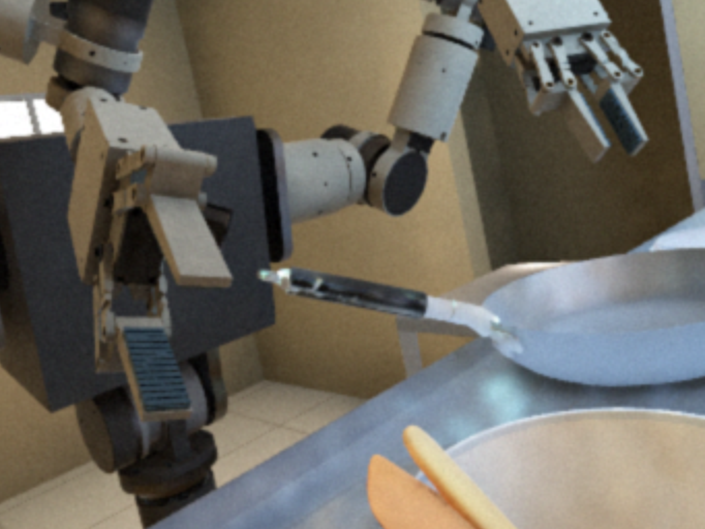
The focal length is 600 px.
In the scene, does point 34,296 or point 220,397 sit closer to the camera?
point 34,296

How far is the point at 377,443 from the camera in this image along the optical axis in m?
0.532

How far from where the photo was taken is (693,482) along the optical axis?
1.066ft

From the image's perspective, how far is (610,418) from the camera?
0.344 meters

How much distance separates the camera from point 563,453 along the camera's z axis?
0.353 metres

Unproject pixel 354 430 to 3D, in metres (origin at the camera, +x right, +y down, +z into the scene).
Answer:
(0.001, 0.153, 0.557)

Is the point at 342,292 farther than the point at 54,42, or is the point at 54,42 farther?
the point at 342,292

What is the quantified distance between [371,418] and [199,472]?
0.917ft

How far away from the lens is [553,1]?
0.512m

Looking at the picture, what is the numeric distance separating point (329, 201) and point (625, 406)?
0.478 meters

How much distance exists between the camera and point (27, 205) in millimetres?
533

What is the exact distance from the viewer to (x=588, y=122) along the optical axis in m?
0.467

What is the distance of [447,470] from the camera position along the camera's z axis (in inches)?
11.56

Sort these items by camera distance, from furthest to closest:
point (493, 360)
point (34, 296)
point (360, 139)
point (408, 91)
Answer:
1. point (360, 139)
2. point (408, 91)
3. point (493, 360)
4. point (34, 296)

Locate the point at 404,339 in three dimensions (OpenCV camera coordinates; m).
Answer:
(0.159, 0.233, 1.873)

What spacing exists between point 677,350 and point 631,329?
169 millimetres

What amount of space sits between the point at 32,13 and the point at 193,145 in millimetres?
248

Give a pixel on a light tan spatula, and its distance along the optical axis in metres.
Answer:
(437, 463), 0.293 metres
